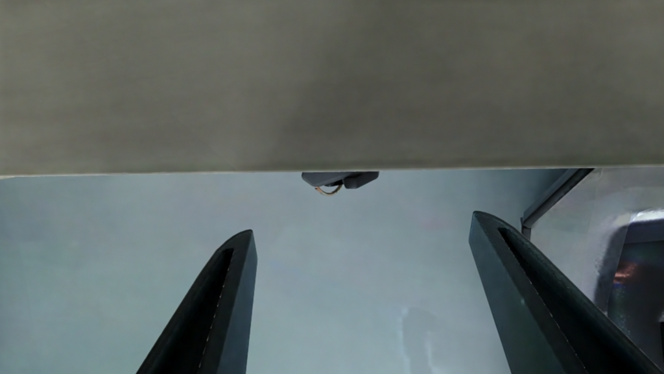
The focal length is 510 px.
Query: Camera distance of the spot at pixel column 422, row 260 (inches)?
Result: Somewhere near 34.0 inches.
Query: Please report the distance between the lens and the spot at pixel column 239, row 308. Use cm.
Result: Close to 10.1 centimeters.
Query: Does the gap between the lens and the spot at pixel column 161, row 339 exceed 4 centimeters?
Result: yes
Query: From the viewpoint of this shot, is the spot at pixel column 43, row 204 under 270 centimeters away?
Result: yes
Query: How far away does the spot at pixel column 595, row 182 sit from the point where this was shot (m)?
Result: Roughly 0.547 meters from the viewpoint.
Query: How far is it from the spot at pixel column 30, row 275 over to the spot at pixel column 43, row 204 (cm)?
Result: Around 17.8 centimeters, point to point.
